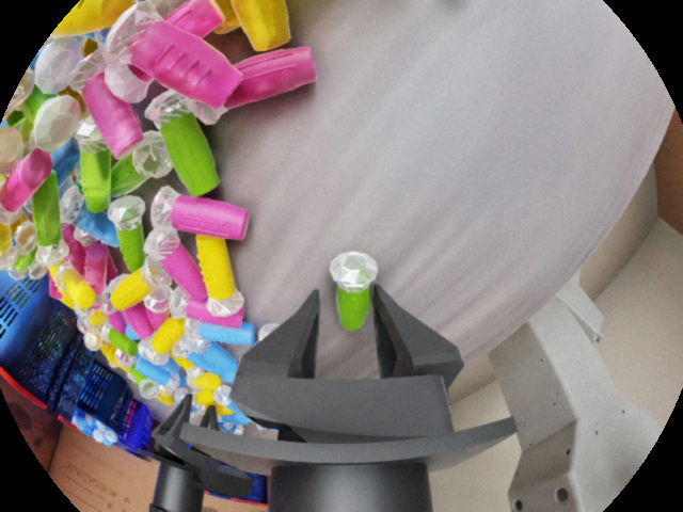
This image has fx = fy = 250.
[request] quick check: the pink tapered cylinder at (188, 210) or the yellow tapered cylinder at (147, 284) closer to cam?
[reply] the pink tapered cylinder
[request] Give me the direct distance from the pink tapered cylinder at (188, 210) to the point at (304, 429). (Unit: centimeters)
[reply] 11.1 cm
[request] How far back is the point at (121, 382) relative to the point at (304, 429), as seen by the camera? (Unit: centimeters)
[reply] 22.5 cm
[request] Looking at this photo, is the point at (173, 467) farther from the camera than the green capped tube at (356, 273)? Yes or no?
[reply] yes
